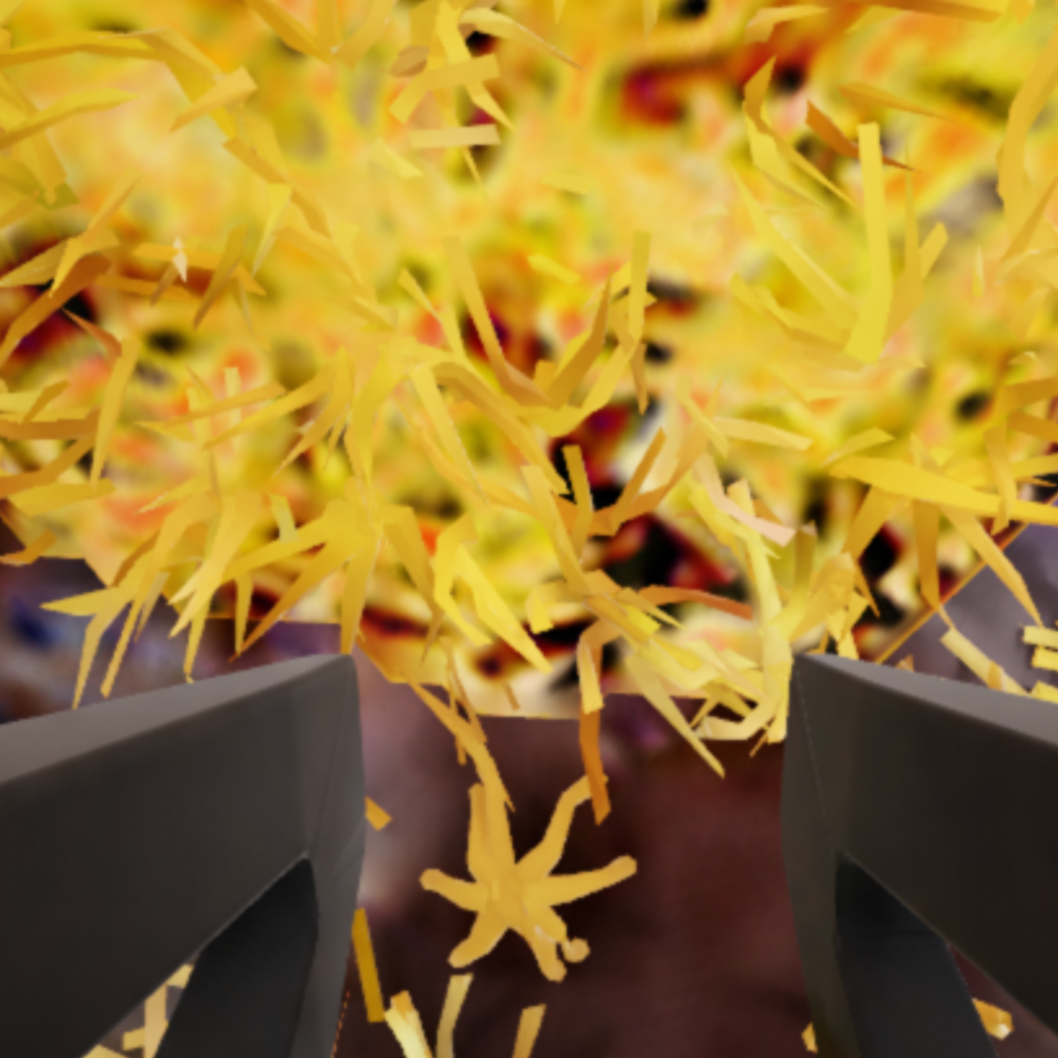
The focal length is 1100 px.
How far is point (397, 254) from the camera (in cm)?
9.6
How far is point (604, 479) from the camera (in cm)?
10.9
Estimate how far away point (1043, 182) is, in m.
0.091
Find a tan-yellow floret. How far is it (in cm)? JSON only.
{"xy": [531, 888], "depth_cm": 9.6}
